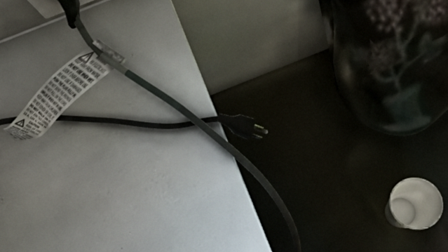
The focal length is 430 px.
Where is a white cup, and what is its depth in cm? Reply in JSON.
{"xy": [415, 199], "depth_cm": 80.7}
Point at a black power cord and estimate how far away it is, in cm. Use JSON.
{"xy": [71, 118], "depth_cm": 49.4}
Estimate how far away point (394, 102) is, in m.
0.773
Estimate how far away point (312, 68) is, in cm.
92.3
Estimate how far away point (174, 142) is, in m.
0.487
